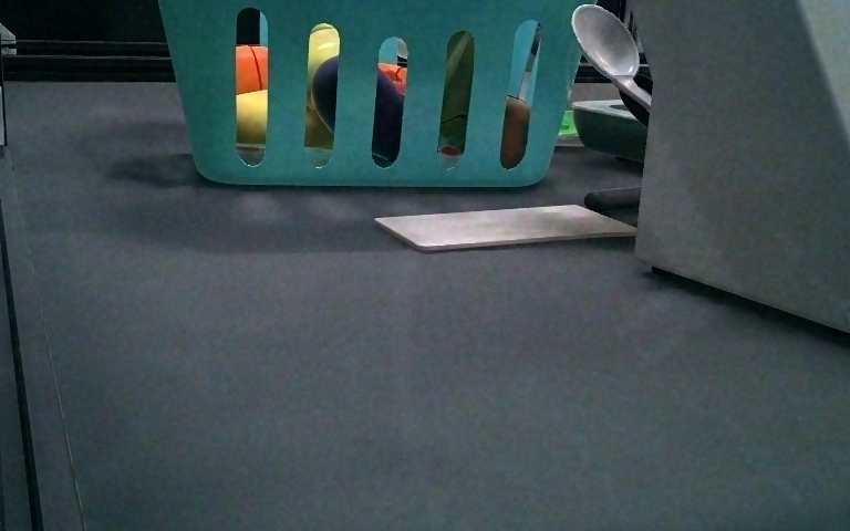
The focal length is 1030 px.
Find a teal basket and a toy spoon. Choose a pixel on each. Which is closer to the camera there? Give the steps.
Teal basket: pixel (501, 60), depth ≈ 48.7 cm
Toy spoon: pixel (615, 59), depth ≈ 40.4 cm
Depths: 40.4 < 48.7
Closer: toy spoon
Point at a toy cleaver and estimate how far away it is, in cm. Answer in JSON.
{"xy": [470, 236], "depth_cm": 41.9}
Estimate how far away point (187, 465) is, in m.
0.23
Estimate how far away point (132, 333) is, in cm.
30.1
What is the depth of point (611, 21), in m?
0.41
